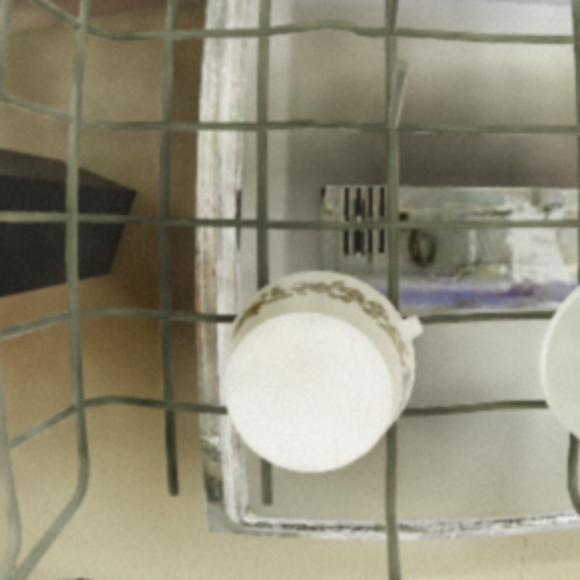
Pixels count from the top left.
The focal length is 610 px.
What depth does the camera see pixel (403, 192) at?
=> 52.7 centimeters
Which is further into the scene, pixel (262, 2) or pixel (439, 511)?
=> Pixel (439, 511)
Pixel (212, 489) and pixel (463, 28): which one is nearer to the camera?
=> Pixel (463, 28)
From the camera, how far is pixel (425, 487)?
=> 56.5 centimeters
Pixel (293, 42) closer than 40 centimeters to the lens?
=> No
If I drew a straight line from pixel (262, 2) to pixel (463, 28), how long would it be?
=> 37.2 centimeters
